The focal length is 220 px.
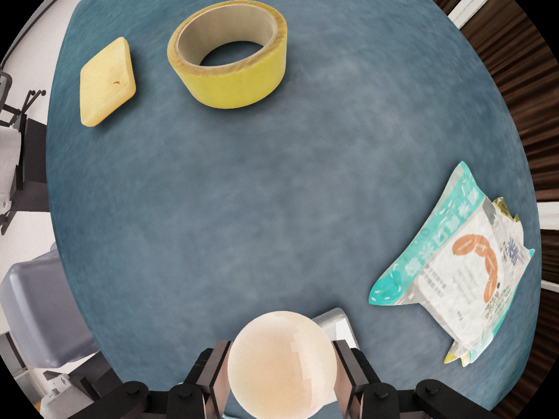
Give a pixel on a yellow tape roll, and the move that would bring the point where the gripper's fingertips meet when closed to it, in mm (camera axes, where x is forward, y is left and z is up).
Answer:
(271, 26), offset (53, 8, 233)

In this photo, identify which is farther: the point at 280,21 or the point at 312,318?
the point at 312,318

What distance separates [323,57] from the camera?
18.4cm

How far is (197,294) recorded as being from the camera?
0.177 metres

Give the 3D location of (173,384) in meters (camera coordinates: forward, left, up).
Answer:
(0.173, 0.123, -0.203)

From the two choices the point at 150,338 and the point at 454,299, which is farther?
the point at 150,338

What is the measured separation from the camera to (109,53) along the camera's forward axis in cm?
15.6

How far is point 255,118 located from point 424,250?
19.6 centimetres

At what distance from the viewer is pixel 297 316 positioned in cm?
8.4

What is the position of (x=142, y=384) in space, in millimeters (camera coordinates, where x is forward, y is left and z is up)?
(47, 48, -61)

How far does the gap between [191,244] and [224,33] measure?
21.5cm

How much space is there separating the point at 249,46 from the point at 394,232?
0.239 meters

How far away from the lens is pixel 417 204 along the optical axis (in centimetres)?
18.0

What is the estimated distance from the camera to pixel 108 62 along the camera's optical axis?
155 mm

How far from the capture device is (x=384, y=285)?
6.66 inches

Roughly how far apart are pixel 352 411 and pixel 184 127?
0.231 meters

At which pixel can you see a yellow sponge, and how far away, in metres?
[109,93], 0.154 metres

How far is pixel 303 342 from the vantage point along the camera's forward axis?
70 mm
